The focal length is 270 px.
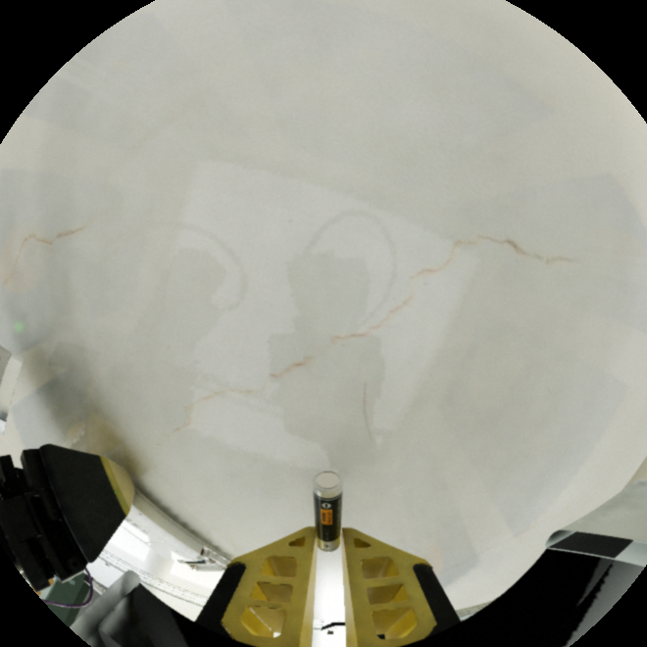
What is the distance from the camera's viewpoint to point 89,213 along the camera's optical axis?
0.08 metres

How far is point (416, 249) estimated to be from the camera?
8.8 centimetres

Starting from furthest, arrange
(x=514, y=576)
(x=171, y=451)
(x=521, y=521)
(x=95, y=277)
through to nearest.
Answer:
1. (x=514, y=576)
2. (x=521, y=521)
3. (x=171, y=451)
4. (x=95, y=277)

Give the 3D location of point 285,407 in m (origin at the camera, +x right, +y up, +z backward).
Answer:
(-0.016, -0.034, -0.105)

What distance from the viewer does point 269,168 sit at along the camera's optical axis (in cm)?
8.1

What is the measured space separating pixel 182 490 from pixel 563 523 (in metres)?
0.39

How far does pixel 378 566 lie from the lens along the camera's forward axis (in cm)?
6.1

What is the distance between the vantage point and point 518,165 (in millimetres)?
76

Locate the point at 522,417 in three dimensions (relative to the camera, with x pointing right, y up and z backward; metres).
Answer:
(0.106, -0.048, -0.106)

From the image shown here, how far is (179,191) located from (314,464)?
0.430 feet

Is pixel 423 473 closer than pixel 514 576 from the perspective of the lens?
Yes

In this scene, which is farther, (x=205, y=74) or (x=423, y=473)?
(x=423, y=473)

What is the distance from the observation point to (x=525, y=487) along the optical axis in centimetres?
12.3

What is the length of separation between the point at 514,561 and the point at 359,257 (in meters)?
0.39

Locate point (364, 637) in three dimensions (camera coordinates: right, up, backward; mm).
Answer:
(9, -70, -28)

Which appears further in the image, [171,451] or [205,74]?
[171,451]

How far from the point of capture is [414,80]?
0.227ft

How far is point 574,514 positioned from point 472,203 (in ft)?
1.18

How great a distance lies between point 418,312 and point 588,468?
9.47 inches

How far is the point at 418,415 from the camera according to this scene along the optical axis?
0.346 feet

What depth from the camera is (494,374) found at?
0.328ft

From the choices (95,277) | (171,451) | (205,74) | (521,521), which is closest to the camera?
(205,74)

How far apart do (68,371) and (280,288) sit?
143mm
